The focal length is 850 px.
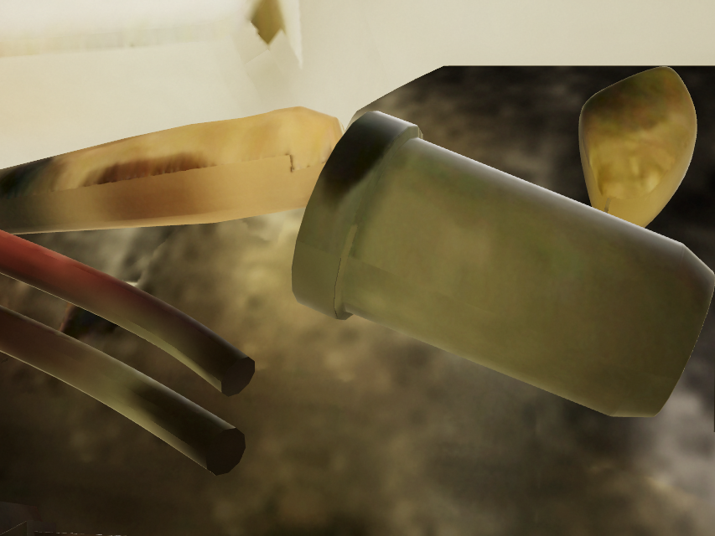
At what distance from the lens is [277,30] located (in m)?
0.23

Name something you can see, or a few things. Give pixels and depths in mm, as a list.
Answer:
- red handled pliers (132, 391): 233 mm
- green pipe fitting (547, 319): 193 mm

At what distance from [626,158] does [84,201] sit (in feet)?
0.52

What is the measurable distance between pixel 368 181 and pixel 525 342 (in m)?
0.05

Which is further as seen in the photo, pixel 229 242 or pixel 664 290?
pixel 229 242

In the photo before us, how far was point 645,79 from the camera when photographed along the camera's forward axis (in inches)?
9.18

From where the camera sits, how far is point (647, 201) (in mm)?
222

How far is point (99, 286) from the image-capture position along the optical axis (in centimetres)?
25.4

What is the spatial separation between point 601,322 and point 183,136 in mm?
132

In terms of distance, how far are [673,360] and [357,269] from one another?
0.246 feet

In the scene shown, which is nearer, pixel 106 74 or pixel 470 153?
pixel 106 74

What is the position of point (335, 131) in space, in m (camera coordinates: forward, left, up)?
(0.244, 0.006, 0.040)

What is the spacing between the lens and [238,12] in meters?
0.22

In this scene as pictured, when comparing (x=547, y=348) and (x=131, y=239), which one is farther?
(x=131, y=239)

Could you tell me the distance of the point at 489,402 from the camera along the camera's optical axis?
0.23 metres

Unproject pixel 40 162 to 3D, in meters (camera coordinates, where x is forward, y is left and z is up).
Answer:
(0.270, 0.101, 0.034)

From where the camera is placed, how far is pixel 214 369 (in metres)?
0.23

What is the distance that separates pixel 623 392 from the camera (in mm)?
193
